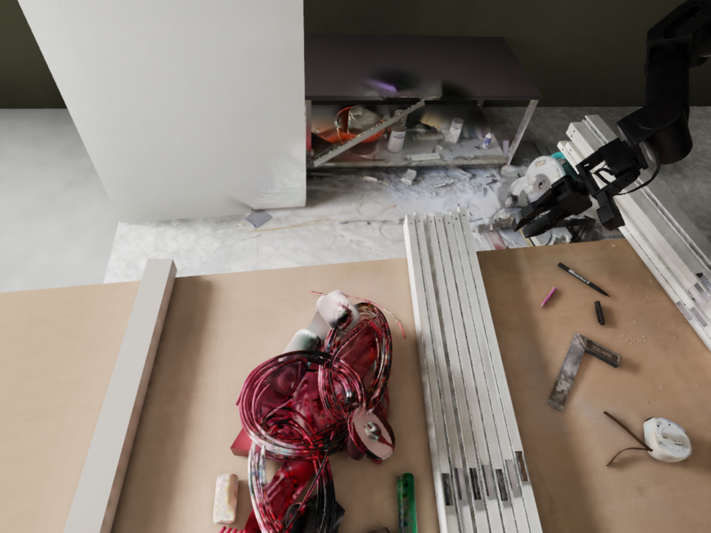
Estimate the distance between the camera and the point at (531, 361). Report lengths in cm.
The camera is 95.4 centimetres from the point at (531, 361).

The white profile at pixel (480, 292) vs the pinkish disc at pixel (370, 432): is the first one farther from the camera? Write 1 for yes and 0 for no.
1

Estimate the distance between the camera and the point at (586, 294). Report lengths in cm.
Maybe 107.6 centimetres.

